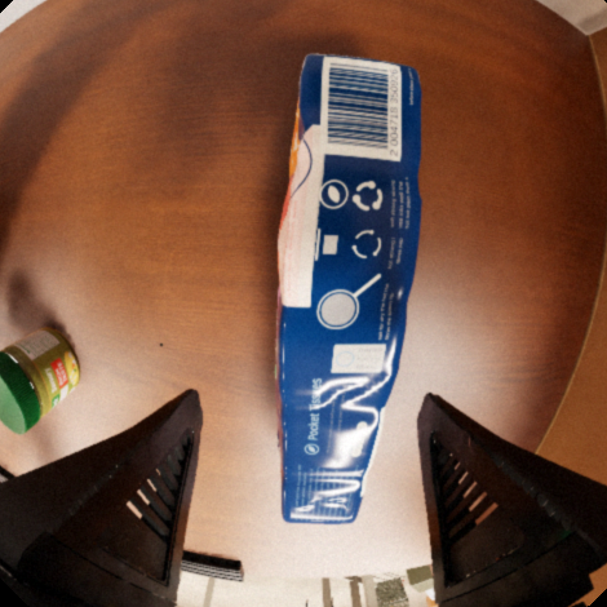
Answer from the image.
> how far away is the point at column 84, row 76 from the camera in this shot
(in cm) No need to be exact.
14 cm.
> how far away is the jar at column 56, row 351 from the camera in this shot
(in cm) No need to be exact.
18 cm.
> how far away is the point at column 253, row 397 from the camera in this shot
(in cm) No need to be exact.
21 cm.
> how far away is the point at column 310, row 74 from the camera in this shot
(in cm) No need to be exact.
9 cm.
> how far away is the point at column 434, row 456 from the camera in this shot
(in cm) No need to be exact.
8 cm.
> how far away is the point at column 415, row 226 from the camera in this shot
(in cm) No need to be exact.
10 cm.
